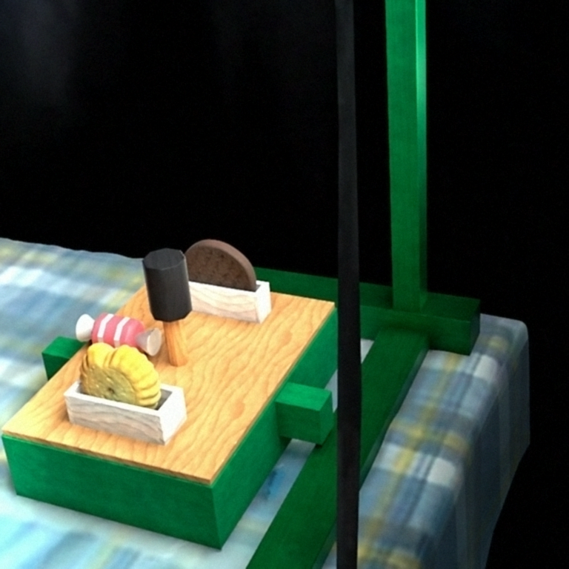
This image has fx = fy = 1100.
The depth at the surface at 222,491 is 50.6 cm.
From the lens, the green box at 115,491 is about 52.4 cm away.
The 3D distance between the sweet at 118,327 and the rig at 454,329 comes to 19.1 cm.
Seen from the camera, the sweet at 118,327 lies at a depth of 57.3 cm.
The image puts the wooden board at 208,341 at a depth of 58.8 cm.
